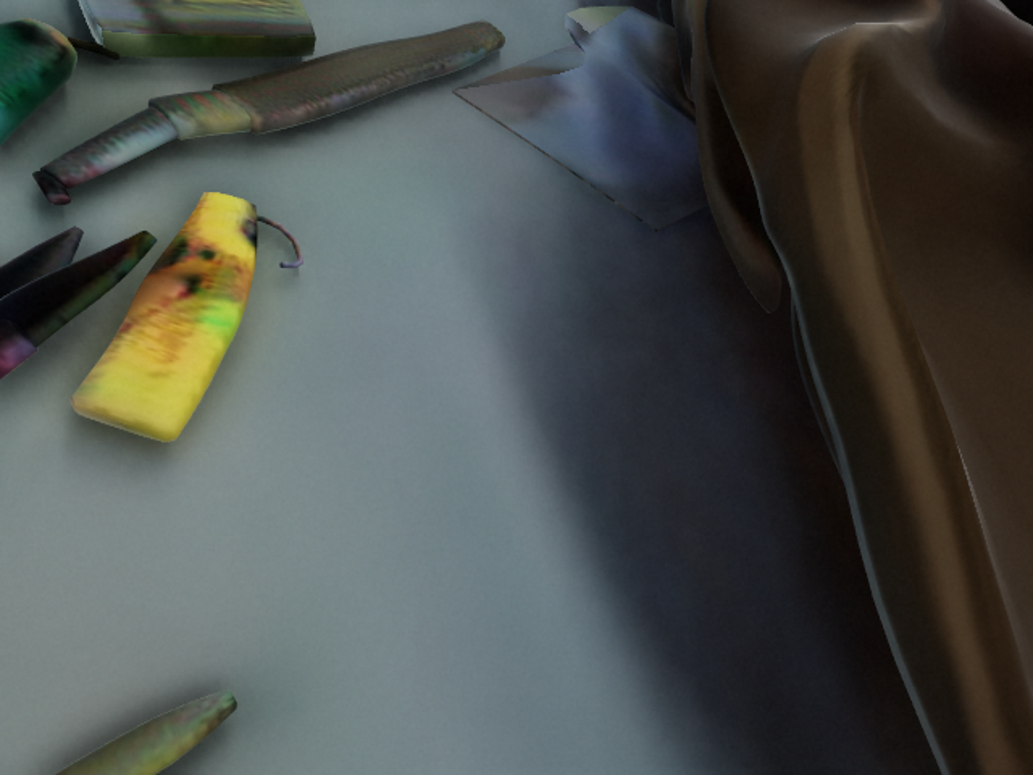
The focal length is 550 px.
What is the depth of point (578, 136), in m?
0.25
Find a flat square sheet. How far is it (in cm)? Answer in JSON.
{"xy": [623, 57], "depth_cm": 30.6}
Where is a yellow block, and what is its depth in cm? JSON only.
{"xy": [204, 301], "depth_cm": 14.2}
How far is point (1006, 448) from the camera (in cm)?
13.2
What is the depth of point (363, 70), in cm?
21.0
